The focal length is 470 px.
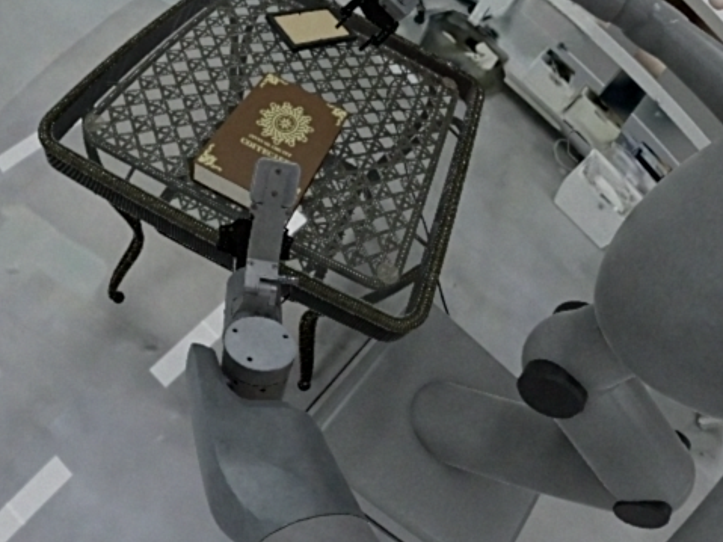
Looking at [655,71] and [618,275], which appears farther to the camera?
[655,71]

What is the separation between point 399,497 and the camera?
2.893 ft

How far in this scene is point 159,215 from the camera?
1.884ft

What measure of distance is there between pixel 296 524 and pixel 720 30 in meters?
2.04

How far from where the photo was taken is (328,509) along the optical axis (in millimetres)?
234

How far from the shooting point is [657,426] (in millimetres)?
588

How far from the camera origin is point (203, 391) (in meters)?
0.30

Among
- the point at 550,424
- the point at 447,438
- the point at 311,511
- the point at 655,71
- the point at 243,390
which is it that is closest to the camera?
the point at 311,511

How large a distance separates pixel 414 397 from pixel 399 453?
0.423ft

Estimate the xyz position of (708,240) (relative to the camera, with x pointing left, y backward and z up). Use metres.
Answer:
(-0.273, -0.295, 0.019)

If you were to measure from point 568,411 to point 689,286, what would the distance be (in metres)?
0.33

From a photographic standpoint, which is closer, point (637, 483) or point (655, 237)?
point (655, 237)

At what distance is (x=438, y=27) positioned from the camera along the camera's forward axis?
181.3cm

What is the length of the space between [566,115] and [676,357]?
183.8 centimetres

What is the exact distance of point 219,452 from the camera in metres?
0.25

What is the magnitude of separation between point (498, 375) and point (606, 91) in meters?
1.50

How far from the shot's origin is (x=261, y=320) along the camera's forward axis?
0.38 metres

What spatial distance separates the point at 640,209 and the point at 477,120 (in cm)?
50.5

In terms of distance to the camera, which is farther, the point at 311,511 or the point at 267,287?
the point at 267,287

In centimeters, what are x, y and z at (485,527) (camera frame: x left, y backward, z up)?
(-26.6, -90.5, -57.6)

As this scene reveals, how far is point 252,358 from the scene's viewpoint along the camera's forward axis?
341mm

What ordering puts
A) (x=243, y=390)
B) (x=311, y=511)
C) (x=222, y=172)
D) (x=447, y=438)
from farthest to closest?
(x=447, y=438) → (x=222, y=172) → (x=243, y=390) → (x=311, y=511)

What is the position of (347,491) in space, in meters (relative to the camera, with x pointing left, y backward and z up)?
(0.009, -0.261, -0.134)
